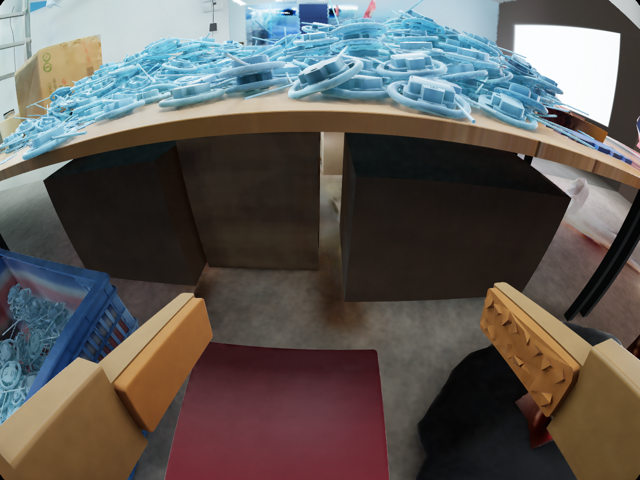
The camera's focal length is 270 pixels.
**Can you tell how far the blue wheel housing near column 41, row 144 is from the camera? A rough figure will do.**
0.23 metres

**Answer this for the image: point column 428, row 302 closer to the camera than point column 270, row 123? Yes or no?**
no

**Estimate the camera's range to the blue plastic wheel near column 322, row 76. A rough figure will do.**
0.28 metres

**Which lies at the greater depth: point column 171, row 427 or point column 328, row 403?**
point column 171, row 427

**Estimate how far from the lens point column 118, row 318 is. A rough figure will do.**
0.53 metres

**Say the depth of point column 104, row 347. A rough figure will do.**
0.48 metres

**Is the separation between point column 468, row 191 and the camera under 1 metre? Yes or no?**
yes

